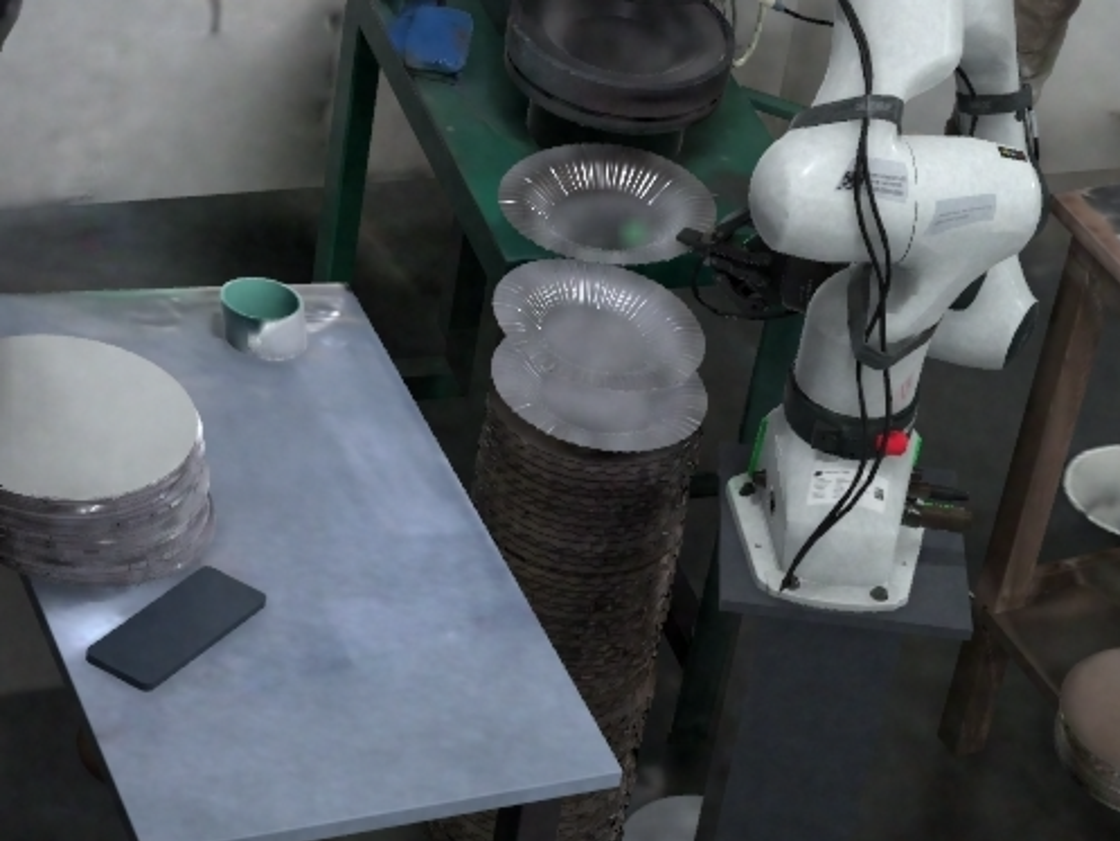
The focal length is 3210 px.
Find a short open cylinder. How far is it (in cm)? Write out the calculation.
Position in the image: (251, 303)
Endpoints: (223, 319), (304, 319)
Span in the image = 304 − 223 = 81 px
True span ≈ 7.5 cm
Distance from the camera = focal length × true span ÷ span in the image = 3210 × 7.5 ÷ 81 = 297.2 cm
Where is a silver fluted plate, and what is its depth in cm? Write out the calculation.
Position in the image: (632, 208)
Endpoints: (500, 205), (714, 205)
Span in the image = 714 − 500 = 214 px
True span ≈ 21.6 cm
Distance from the camera = focal length × true span ÷ span in the image = 3210 × 21.6 ÷ 214 = 324.0 cm
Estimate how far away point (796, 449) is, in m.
2.857
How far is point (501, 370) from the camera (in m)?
3.158
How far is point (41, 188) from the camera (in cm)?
450.3
